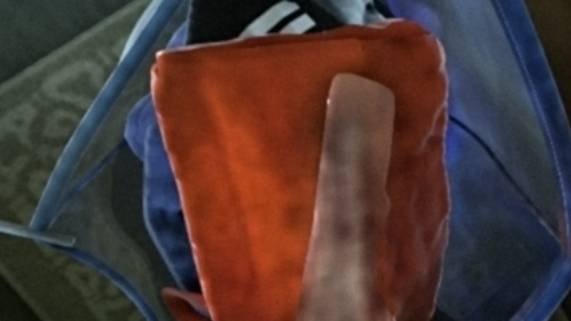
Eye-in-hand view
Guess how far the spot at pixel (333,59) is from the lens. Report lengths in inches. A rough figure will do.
12 inches
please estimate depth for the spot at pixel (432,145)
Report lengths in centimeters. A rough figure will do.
37 centimeters
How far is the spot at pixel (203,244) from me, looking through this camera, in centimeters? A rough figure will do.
33 centimeters
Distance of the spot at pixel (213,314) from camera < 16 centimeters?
nope
